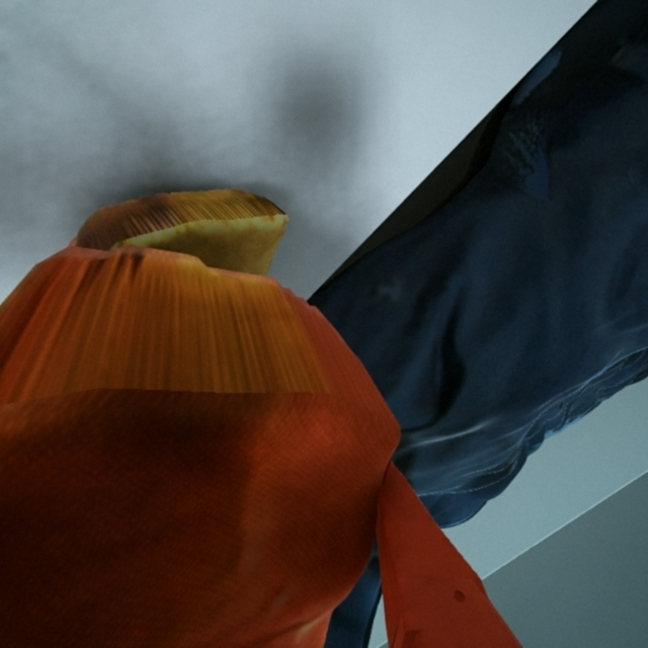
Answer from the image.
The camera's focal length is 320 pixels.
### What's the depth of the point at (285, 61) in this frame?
It's 0.135 m away.

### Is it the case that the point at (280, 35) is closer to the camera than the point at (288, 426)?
no

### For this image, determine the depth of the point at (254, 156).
About 0.153 m.

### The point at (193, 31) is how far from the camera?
It's about 0.119 m away.

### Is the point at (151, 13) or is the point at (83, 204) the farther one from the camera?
I'd go with the point at (83, 204).

